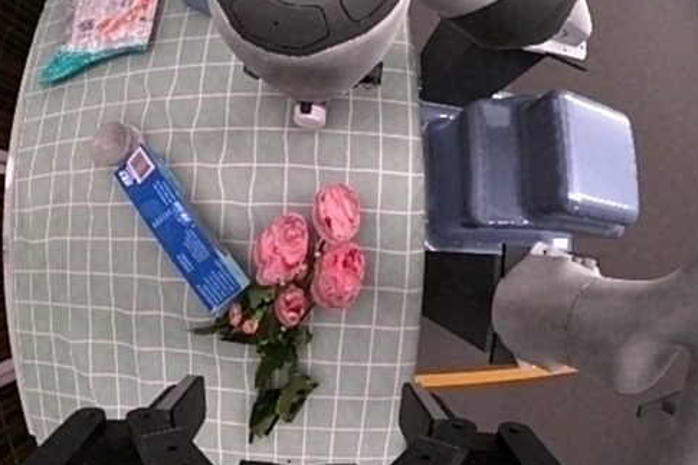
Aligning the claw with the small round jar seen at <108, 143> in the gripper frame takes 253 mm left and 202 mm up.
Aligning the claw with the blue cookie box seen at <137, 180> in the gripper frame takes 194 mm left and 143 mm up.
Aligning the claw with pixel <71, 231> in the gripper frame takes 340 mm left and 94 mm up.
